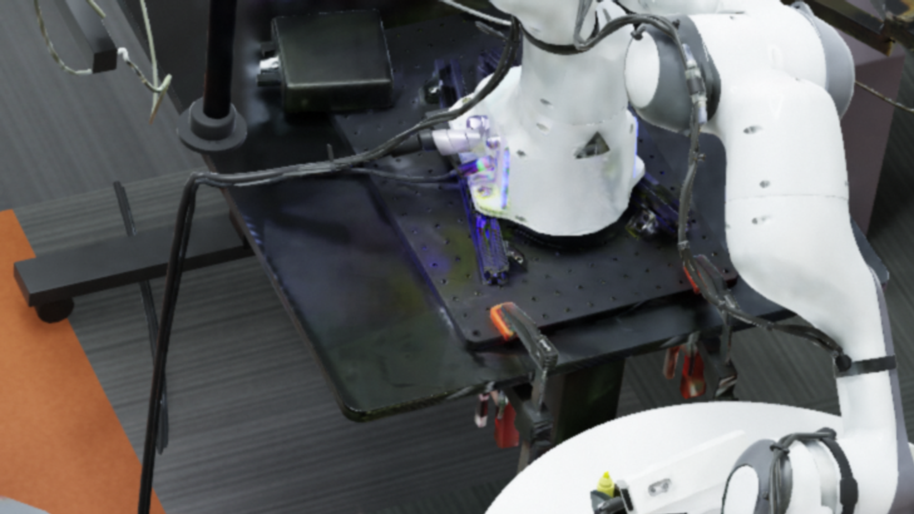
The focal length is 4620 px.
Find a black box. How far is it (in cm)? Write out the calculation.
Position in the image: (304, 62)
Edge pixels: (259, 66), (389, 57)
Span in pixels = √((389 - 259)² + (66 - 57)²) = 130 px
True span ≈ 13.5 cm
Depth = focal length · true span / span in pixels = 4620 · 13.5 / 130 = 479.8 cm
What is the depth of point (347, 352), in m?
4.574
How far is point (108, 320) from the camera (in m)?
5.605
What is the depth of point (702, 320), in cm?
466.6
